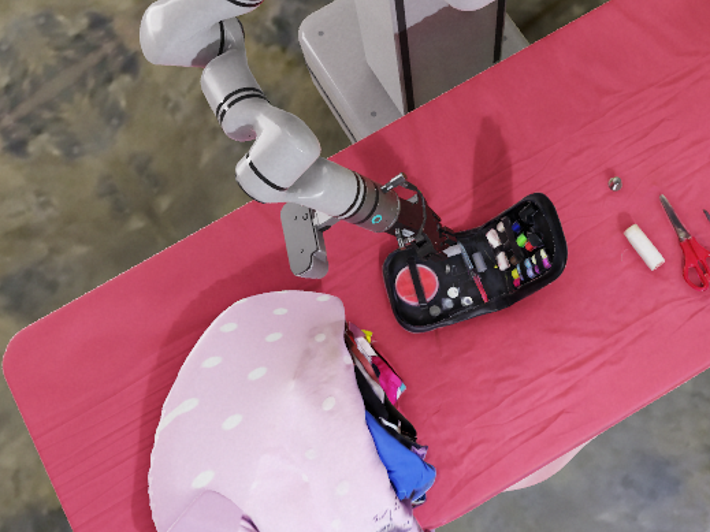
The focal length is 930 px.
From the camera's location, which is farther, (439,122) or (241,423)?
(439,122)

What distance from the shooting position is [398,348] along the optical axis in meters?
1.249

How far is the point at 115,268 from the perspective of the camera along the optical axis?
2.182m

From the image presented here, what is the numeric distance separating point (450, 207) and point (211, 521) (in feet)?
1.710

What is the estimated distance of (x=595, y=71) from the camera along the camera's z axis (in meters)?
1.324

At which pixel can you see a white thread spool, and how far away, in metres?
(649, 255), 1.224 metres

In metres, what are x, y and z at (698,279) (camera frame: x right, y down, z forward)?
(0.458, 0.018, 1.231)

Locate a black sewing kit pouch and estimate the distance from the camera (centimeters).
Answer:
(510, 246), 121.5 centimeters

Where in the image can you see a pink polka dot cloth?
(311, 498)

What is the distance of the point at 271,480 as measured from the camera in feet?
3.652

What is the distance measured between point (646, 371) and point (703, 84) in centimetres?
42.2

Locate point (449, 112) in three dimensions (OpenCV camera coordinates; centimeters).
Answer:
(13.5, -22.0, 133.1)

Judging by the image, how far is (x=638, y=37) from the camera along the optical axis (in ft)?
4.369

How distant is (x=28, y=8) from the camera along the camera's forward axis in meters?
2.384

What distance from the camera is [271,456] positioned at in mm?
1129

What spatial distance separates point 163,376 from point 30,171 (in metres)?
1.190

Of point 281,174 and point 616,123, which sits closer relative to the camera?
point 281,174

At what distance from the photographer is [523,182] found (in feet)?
4.239

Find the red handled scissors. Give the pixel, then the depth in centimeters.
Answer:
(684, 235), 124.2 centimeters

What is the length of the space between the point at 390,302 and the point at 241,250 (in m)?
0.225

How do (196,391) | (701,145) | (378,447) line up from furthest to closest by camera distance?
(701,145), (196,391), (378,447)
